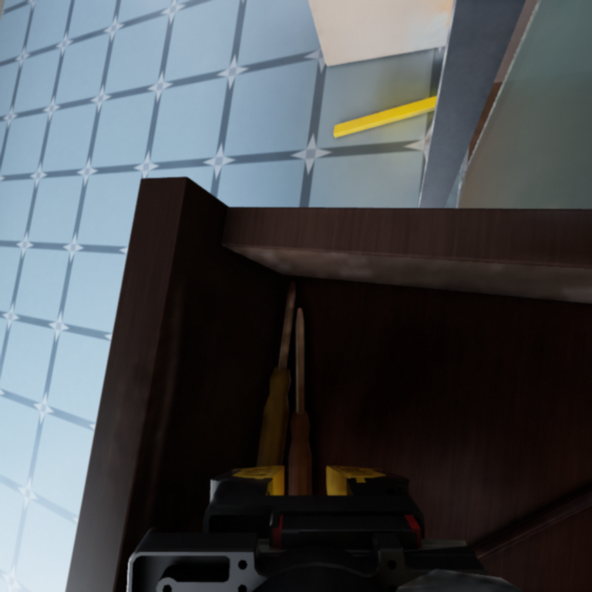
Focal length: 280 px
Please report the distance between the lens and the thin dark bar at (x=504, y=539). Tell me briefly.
The distance between the lens and the thin dark bar at (x=504, y=539) is 15.3 centimetres.
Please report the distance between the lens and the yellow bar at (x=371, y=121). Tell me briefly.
The distance between the lens and the yellow bar at (x=371, y=121) is 111.4 centimetres.
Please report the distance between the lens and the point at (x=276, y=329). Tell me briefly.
The distance between the lens and the point at (x=276, y=329) is 21.5 centimetres.
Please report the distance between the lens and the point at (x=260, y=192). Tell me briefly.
The distance between the lens and the point at (x=260, y=192) is 127.7 centimetres.
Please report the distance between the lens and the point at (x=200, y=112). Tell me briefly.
The distance between the lens and the point at (x=200, y=112) is 144.6 centimetres.
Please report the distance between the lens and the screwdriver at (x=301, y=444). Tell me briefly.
The distance between the lens and the screwdriver at (x=301, y=444) is 18.7 centimetres.
